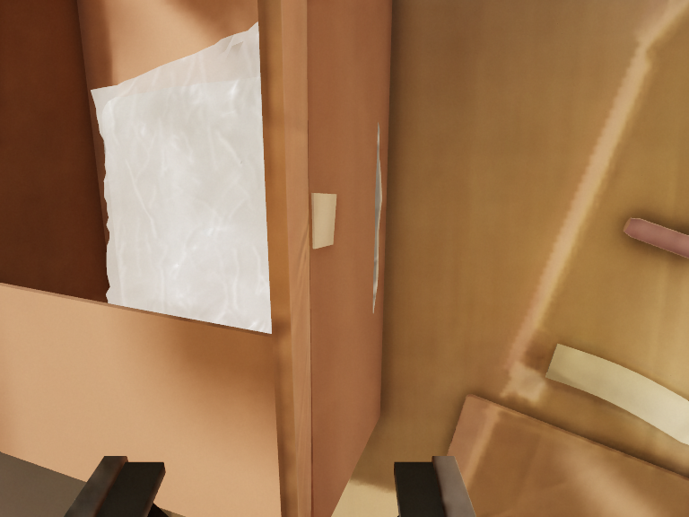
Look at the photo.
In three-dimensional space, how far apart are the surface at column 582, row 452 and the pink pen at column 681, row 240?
about 11.5 cm
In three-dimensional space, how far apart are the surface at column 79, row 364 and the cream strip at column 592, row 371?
about 23.7 cm
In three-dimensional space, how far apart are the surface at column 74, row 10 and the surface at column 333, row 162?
about 21.5 cm
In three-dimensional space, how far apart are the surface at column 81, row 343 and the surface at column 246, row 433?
about 8.4 cm
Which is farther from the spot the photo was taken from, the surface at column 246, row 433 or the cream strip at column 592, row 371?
the cream strip at column 592, row 371
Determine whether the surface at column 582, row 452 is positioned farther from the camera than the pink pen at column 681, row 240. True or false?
true
